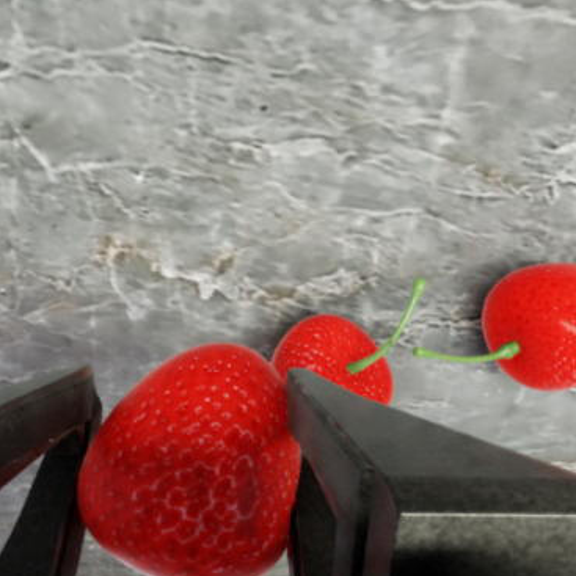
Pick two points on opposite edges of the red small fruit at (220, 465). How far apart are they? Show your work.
Actual size ≈ 3.6 cm
Edges: (82, 465), (299, 465)
Apparent size = 299 - 82 = 217 px
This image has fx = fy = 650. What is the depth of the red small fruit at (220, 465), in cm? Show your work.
Depth = focal length · actual size / apparent size = 650 · 3.6 / 217 = 10.8 cm
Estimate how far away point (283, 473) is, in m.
0.107
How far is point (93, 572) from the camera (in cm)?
28.3
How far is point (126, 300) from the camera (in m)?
0.213
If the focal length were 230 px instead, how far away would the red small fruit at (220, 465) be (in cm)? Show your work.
Depth = focal length · actual size / apparent size = 230 · 3.6 / 217 = 3.8 cm
